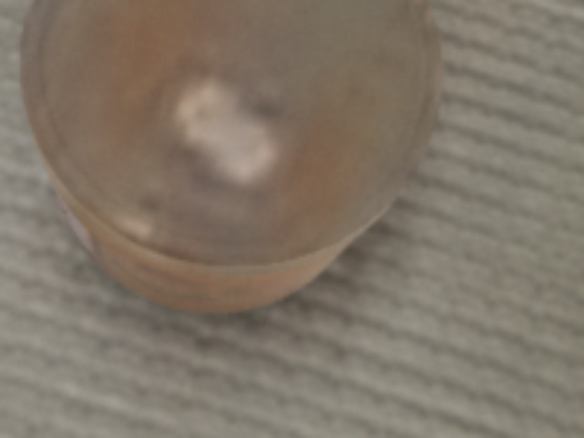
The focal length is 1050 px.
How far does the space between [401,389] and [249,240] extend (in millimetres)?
84

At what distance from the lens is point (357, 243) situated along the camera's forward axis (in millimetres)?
269

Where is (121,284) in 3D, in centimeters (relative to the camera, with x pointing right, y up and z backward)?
(-4.3, -1.6, -25.8)

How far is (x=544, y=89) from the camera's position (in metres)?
0.286

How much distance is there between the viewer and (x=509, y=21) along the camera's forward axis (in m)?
0.290

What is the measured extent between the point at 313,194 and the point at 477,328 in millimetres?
87

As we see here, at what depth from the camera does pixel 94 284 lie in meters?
0.257

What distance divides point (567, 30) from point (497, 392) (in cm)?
10.1

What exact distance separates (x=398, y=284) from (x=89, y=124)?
10.3 centimetres

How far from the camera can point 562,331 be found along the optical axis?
270mm

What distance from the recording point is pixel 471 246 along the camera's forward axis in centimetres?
27.3

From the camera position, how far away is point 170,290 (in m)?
0.232

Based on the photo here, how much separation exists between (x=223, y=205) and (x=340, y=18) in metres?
0.045

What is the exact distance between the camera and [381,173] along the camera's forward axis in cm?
20.2

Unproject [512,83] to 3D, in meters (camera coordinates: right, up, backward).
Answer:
(0.058, 0.036, -0.285)

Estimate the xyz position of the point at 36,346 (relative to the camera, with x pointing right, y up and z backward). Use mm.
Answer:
(-62, -31, -251)

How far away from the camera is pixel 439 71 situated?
209 mm
